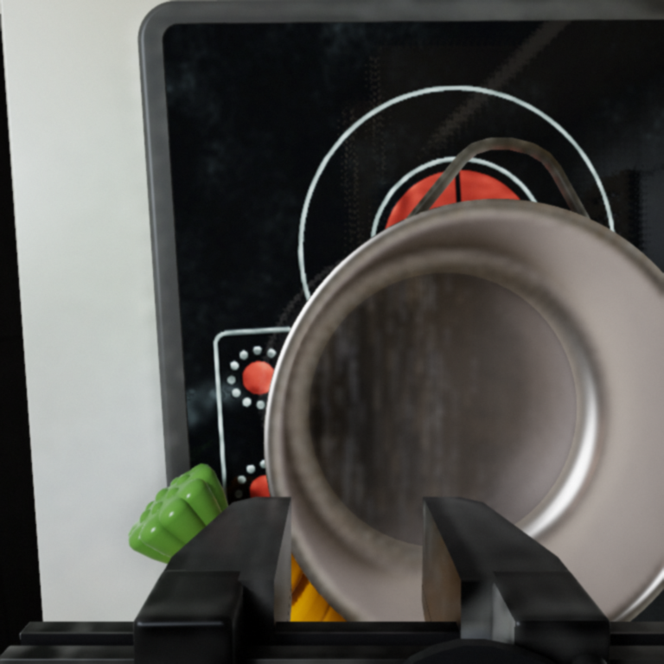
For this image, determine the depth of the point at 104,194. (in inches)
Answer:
8.5 in
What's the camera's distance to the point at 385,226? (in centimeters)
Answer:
22.2 cm
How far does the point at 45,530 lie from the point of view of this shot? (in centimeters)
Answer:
21.6 cm
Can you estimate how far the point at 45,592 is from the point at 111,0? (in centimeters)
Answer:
19.0 cm
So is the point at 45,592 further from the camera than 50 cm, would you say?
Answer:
no
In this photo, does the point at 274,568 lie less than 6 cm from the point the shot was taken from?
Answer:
no
